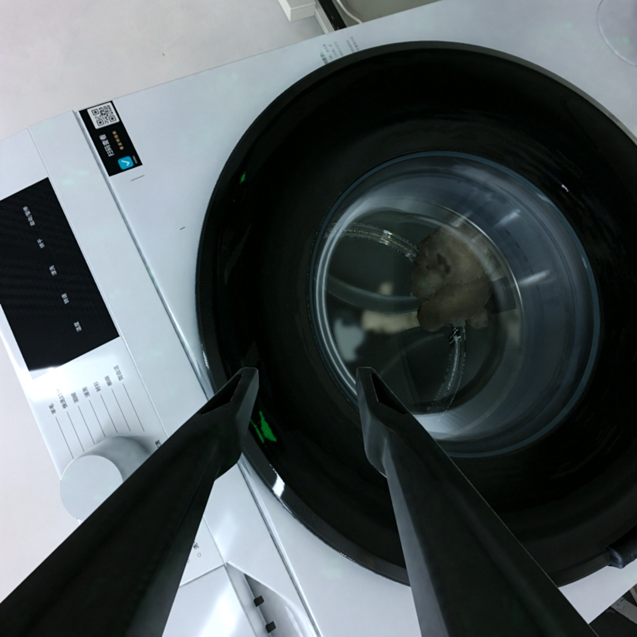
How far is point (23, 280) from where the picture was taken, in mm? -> 261
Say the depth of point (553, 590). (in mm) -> 35
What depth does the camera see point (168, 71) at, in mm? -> 882
